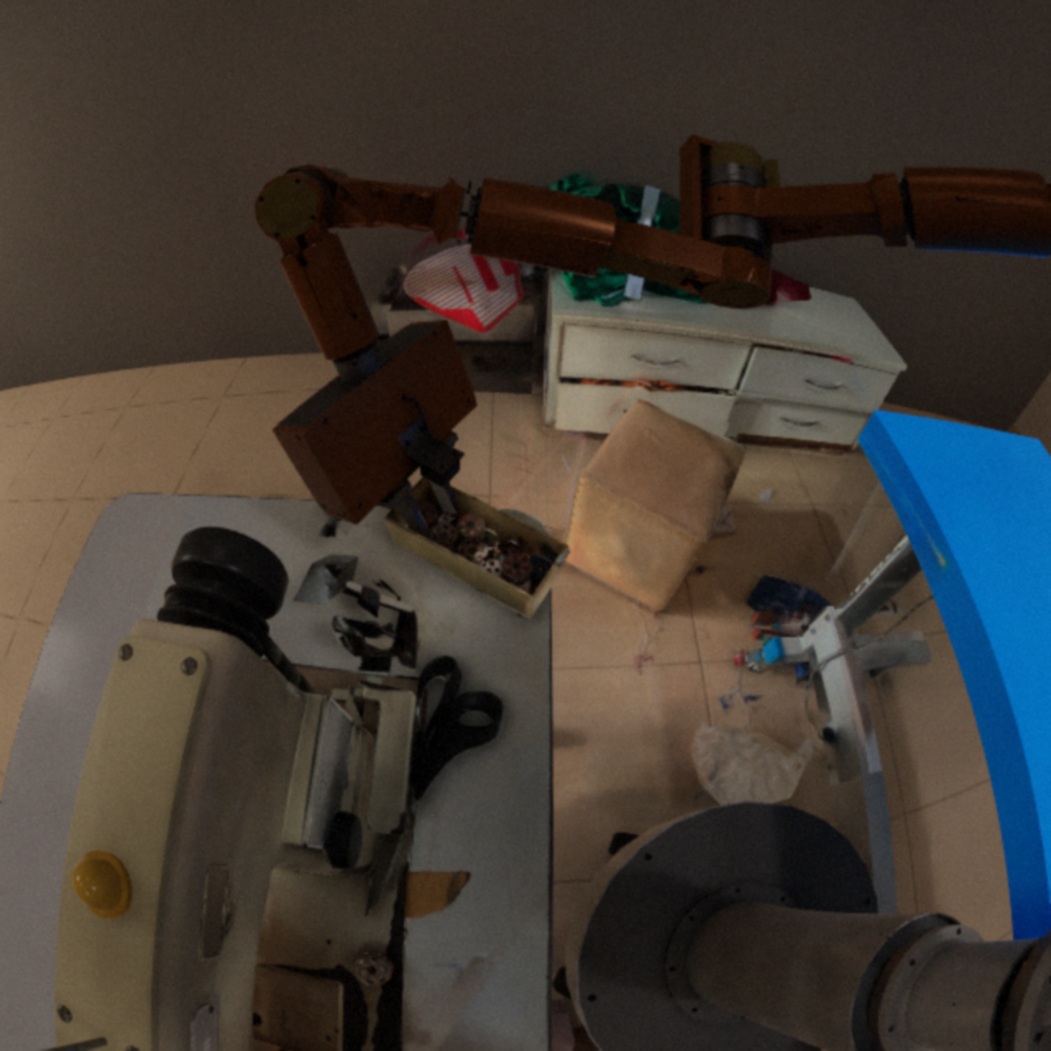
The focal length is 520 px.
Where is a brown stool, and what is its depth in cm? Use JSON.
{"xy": [679, 463], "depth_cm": 107.6}
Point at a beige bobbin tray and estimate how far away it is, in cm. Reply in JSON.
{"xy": [496, 518], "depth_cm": 46.0}
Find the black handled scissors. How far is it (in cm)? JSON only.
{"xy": [445, 725], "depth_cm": 36.9}
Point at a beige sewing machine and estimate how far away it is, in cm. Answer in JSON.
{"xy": [201, 805], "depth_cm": 15.5}
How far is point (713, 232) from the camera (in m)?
0.340
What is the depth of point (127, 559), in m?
0.447
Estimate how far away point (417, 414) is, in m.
0.384
